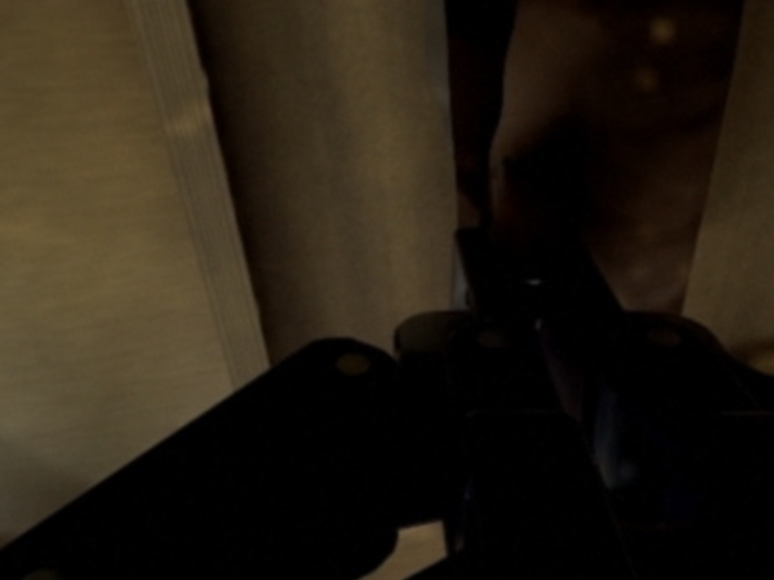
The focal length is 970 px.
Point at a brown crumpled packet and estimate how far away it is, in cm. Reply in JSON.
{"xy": [620, 41], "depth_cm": 13.7}
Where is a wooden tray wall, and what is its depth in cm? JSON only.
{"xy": [170, 77], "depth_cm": 14.0}
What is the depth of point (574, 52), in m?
0.138
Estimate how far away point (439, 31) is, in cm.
16.2
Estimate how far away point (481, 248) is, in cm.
15.5
